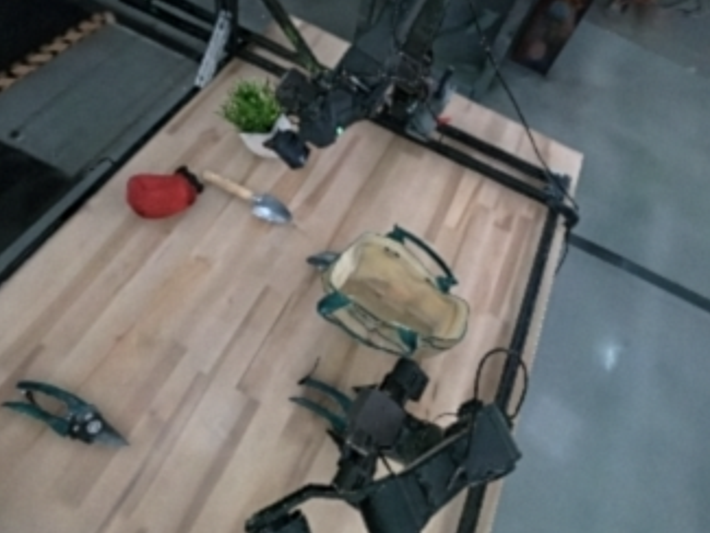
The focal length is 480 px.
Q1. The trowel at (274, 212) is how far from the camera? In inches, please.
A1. Approximately 33.0 in.

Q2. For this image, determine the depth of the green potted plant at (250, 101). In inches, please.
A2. Approximately 31.7 in.

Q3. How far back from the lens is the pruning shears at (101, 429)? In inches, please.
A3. Approximately 26.5 in.

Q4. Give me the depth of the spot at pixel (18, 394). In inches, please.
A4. Approximately 27.0 in.

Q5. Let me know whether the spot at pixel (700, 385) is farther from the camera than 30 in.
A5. Yes.

